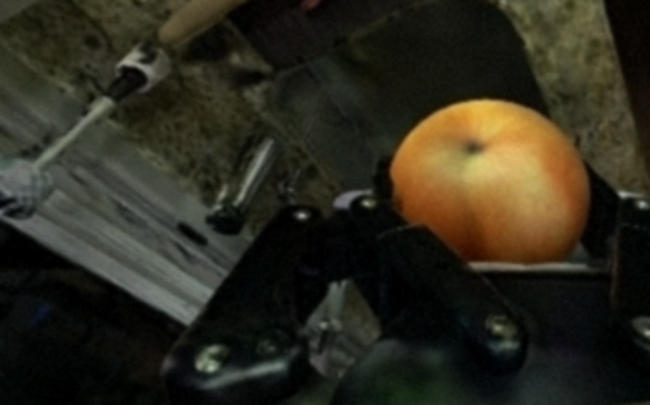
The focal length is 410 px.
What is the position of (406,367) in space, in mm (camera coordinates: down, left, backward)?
(28, -15, -74)

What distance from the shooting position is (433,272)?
83 mm

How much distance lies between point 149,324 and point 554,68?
70.9 cm

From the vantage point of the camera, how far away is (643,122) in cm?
143.3

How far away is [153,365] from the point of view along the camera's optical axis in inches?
28.31

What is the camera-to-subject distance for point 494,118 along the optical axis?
11.8cm

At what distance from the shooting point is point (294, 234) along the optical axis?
0.361 feet

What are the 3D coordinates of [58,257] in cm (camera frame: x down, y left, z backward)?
(6.6, 34.9, -65.1)

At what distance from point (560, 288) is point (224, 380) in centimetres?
6.8

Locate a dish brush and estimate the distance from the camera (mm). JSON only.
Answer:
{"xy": [149, 64], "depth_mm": 623}

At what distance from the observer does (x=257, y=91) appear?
0.66m

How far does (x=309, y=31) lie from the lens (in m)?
0.54

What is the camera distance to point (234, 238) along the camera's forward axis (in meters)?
0.78
